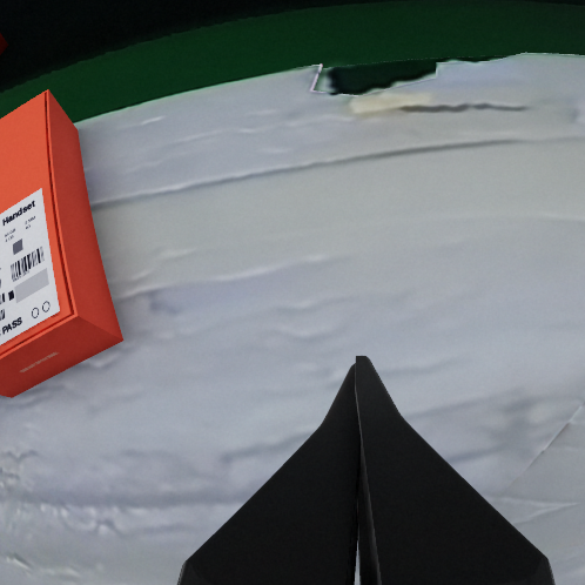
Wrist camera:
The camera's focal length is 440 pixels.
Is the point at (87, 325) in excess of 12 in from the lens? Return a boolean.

false

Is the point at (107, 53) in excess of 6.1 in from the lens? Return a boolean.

true

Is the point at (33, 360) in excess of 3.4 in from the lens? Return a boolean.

true

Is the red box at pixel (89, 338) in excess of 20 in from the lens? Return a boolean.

false

